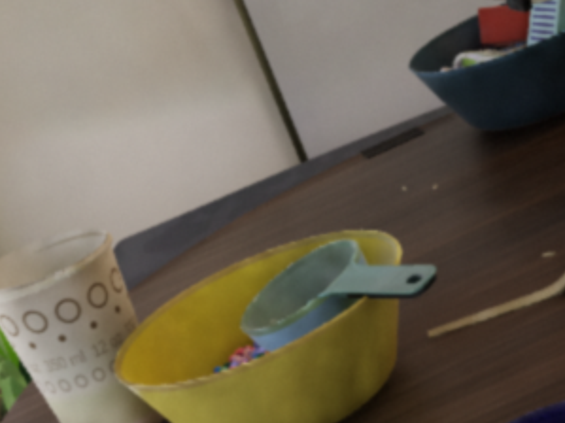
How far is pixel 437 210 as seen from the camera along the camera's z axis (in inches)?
51.01

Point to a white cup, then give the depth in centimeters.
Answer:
(36, 301), 107.4 centimeters

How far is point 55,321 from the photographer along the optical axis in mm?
1079

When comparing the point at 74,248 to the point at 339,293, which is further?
the point at 74,248

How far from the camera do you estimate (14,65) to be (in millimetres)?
2803

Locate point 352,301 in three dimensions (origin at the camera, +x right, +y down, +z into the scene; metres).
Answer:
(0.038, 0.049, 1.022)

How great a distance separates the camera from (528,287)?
43.02 inches

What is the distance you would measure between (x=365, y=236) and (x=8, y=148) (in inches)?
71.35

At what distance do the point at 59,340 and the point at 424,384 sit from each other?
219 mm

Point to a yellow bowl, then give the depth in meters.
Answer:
[301, 401], 0.989 meters

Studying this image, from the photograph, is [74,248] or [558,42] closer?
[74,248]

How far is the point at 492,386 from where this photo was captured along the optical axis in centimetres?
98.2

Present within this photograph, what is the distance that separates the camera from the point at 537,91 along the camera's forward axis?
1.368 meters

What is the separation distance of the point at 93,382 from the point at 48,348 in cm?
3.4

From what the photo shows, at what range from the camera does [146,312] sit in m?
1.340

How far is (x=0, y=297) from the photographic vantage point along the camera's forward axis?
1.076 m

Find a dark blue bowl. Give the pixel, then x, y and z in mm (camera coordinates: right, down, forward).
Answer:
[554, 67], at (198, -105, 1357)

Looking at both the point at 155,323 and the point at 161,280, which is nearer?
the point at 155,323

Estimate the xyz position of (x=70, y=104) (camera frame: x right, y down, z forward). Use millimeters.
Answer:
(-324, -163, 2824)

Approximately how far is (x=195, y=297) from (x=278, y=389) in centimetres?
15.7
